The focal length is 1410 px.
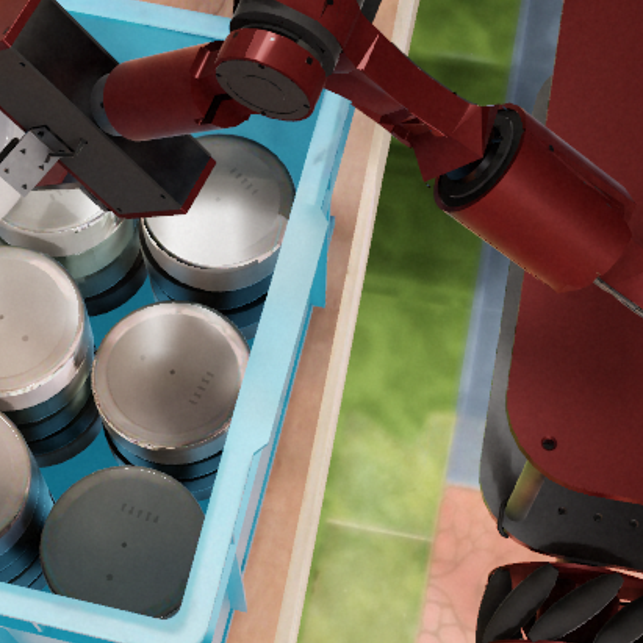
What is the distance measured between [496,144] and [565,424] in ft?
1.281

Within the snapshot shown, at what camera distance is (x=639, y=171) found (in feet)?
4.050

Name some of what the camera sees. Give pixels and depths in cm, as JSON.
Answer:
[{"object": "round cap", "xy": [25, 341], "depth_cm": 95.8}]

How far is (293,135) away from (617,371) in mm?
329

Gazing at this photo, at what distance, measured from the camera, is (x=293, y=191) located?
1035 millimetres

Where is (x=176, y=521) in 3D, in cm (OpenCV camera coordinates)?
(-9.7, 13.4, 93.6)

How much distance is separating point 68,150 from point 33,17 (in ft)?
0.315

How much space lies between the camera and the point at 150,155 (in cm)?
86.6

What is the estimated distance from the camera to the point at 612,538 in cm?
128.4

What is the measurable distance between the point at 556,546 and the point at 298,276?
0.503 meters

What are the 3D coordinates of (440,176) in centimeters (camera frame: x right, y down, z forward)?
(6.9, -8.5, 84.5)

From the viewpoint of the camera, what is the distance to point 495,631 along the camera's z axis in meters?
1.260

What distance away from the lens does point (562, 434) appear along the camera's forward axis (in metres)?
1.133

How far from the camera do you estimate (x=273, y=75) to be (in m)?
0.725

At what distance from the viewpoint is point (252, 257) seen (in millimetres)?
1012
